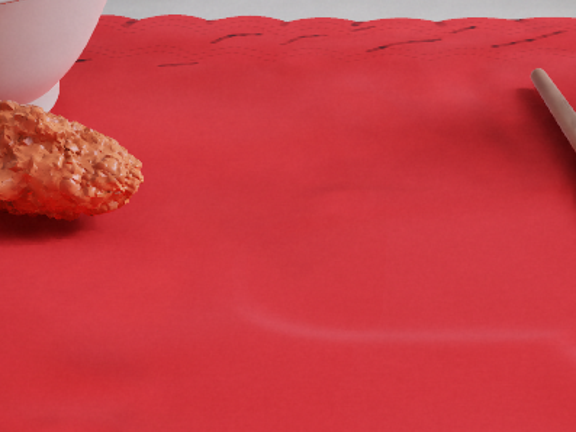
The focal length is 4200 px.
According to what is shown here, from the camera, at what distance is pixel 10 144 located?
1.13m

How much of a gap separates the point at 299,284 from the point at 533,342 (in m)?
0.07

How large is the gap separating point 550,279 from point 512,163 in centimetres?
8.6

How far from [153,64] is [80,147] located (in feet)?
0.45

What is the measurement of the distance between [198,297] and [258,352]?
4.3 centimetres

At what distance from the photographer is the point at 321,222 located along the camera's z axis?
3.759ft

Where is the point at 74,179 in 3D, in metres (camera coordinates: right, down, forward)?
(-0.057, -0.010, 1.125)

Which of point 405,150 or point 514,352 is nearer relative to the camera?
point 514,352

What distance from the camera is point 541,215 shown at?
3.770ft

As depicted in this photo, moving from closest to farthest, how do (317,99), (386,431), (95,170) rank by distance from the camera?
1. (386,431)
2. (95,170)
3. (317,99)

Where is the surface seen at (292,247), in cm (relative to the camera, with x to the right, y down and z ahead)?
(0.1, 0.8, 113.0)

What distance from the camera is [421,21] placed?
4.267ft

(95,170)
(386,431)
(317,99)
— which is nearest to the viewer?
(386,431)

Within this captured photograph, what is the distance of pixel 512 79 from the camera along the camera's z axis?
1.25 m

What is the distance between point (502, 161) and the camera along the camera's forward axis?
1.19m

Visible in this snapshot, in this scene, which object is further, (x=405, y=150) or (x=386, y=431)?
(x=405, y=150)

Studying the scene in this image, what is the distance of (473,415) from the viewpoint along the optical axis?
102.4 centimetres

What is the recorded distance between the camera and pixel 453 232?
1138mm

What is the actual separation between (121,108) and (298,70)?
6.1cm

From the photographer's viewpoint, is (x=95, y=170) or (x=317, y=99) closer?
(x=95, y=170)

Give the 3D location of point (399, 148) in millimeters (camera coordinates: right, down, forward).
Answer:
(32, -19, 1197)

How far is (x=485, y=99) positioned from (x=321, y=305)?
0.16 meters

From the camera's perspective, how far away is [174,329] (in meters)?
1.08
